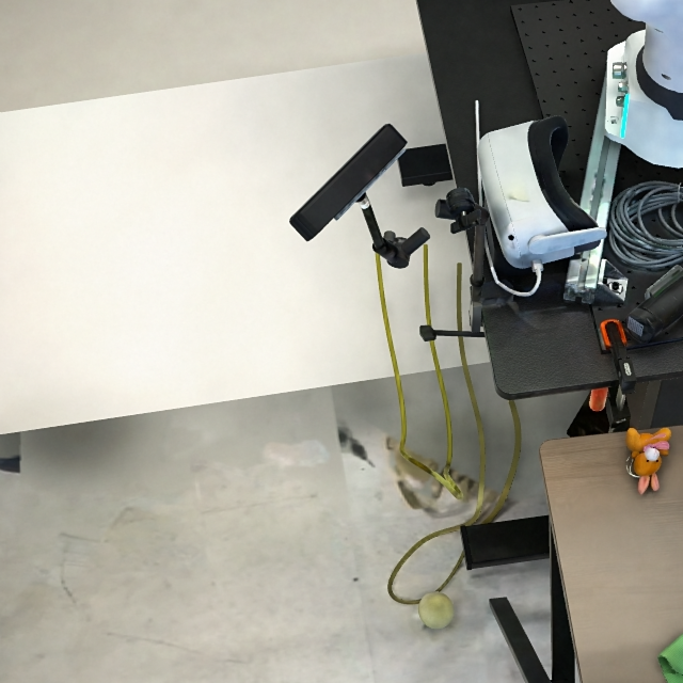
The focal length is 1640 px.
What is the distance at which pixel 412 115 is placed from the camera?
3303 mm

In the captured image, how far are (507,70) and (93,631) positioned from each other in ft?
3.83

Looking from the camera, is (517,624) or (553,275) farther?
(517,624)

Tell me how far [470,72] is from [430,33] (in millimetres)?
93

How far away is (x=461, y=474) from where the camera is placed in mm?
2884

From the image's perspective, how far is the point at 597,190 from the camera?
2.21 metres

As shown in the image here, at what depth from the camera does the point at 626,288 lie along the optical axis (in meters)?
2.16

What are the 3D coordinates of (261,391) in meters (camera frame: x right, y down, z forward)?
(-0.145, 0.090, 2.990)

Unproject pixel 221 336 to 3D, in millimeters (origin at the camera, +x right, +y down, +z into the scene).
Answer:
(-224, -9, 3054)

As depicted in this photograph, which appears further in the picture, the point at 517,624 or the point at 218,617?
the point at 218,617

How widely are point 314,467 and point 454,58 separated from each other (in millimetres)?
846

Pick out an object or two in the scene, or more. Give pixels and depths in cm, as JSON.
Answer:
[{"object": "black cylinder", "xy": [652, 319], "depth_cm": 208.1}, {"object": "headset", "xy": [511, 156], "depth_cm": 211.3}, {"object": "tennis ball", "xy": [439, 612], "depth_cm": 269.3}]

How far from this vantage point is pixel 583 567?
2.02m

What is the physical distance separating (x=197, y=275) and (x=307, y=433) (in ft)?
1.33

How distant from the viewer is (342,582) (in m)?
2.79

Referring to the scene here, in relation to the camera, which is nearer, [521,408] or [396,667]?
[396,667]

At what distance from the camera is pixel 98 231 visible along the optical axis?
319.2cm

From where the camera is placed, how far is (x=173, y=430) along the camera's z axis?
116.39 inches
